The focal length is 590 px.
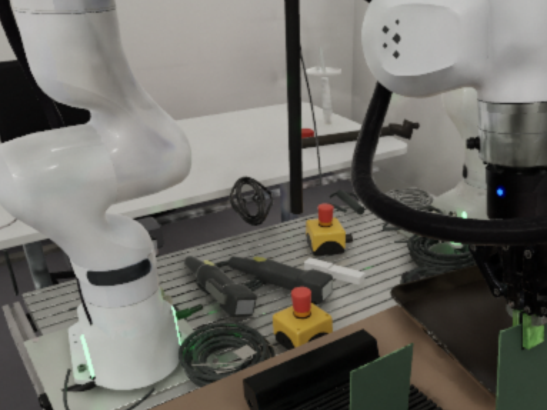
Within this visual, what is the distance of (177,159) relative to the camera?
0.85 metres

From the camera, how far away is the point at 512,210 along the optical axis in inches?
18.12

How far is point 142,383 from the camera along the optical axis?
2.988ft

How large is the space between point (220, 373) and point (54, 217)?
336 mm

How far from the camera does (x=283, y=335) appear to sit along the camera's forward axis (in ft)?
3.27

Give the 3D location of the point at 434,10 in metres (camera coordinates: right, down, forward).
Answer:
(0.118, -0.139, 0.436)

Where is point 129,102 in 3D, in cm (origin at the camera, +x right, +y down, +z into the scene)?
(-17.5, -12.3, 78.3)

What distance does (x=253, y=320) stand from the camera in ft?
3.57

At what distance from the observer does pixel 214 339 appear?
985mm

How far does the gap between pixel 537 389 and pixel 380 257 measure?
2.472ft

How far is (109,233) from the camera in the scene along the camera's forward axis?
823mm

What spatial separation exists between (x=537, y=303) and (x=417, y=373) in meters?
0.29

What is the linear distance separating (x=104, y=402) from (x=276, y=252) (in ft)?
1.76

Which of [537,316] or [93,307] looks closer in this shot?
[537,316]

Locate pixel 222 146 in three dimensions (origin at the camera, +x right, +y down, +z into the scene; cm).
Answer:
(-13.9, -15.8, 174.3)

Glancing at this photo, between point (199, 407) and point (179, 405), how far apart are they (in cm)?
2.6

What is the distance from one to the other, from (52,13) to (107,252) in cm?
29.4

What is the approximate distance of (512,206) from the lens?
18.08 inches

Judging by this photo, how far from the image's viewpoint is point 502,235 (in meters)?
0.38
